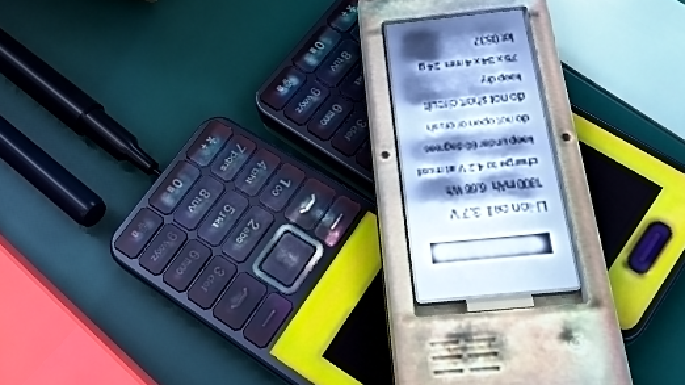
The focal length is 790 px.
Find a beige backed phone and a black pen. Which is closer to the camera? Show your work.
Beige backed phone: at (453, 380), depth ≈ 16.4 cm
Black pen: at (5, 53), depth ≈ 23.5 cm
Depths: 16.4 < 23.5
Answer: beige backed phone
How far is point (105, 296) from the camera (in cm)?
21.3
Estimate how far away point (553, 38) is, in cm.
19.5
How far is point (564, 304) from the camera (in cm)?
17.3
